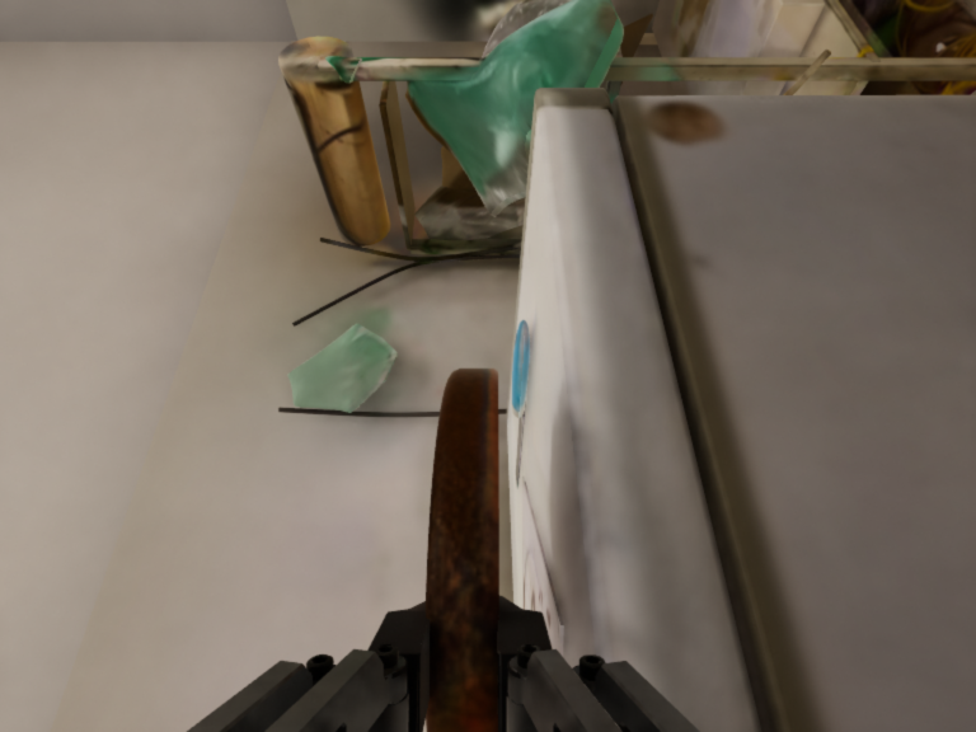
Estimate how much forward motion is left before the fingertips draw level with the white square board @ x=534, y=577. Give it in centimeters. 19
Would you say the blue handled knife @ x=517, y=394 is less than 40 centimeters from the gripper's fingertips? Yes.
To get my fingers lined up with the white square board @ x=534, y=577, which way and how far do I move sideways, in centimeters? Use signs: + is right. +4
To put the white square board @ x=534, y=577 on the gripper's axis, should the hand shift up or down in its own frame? down
